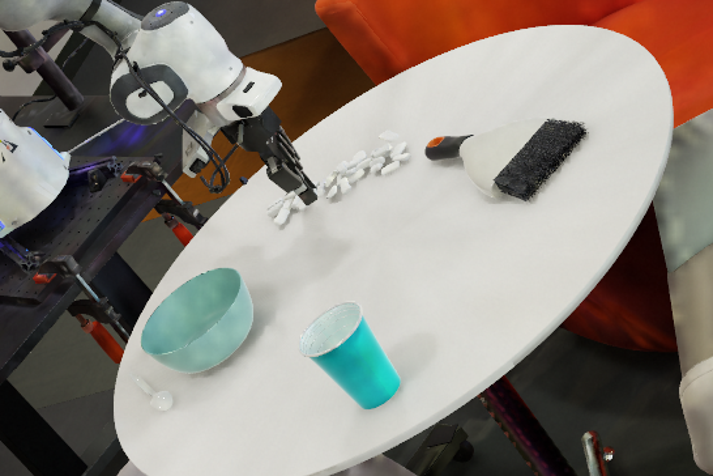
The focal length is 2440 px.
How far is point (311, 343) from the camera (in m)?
3.077
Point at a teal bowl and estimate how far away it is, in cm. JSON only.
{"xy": [217, 328], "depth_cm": 332.7}
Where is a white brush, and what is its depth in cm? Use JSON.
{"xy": [515, 156], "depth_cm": 330.3}
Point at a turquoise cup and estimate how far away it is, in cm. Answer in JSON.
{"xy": [323, 343], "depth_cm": 308.9}
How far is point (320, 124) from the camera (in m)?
3.774
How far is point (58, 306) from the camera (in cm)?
362.6
